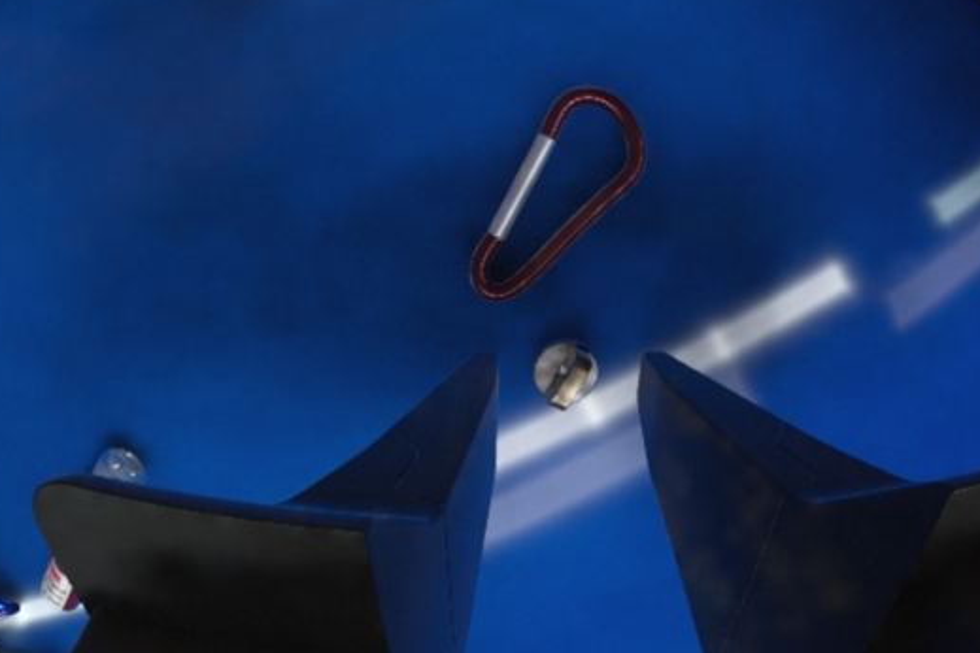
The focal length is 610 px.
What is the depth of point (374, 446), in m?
0.067
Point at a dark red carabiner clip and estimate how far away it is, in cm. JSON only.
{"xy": [508, 289], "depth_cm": 11.4}
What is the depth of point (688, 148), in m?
0.115
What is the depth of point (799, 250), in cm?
11.8
